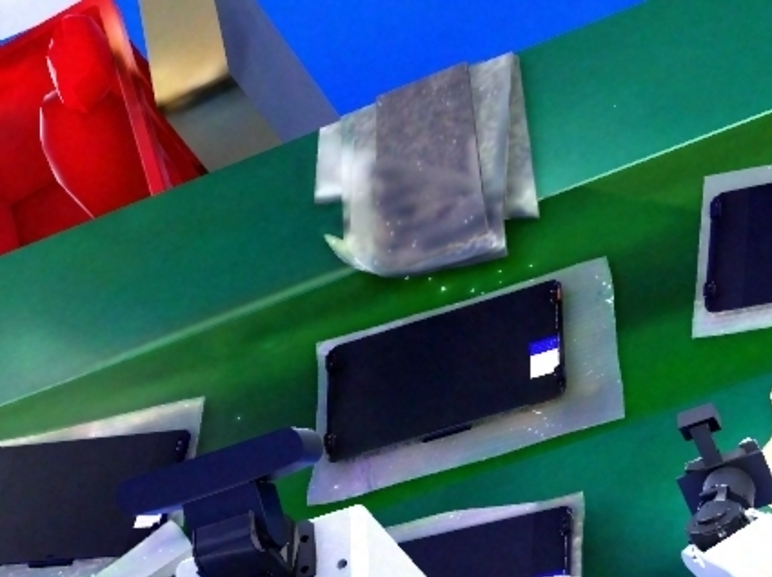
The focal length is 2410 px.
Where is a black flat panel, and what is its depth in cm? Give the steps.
Position in the image: (475, 360)
Edges: (327, 410), (563, 338)
Span in the image = sqrt((563 - 327)^2 + (410 - 338)^2) = 247 px
Actual span: about 33.7 cm
Distance = focal length * actual span / span in the image = 2410 * 33.7 / 247 = 328.8 cm
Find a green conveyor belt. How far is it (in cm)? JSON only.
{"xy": [651, 247], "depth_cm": 315.5}
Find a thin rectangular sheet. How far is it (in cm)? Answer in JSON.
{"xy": [435, 523], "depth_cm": 297.3}
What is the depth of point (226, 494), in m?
2.01
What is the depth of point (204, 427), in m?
3.28
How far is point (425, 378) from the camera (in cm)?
315.9
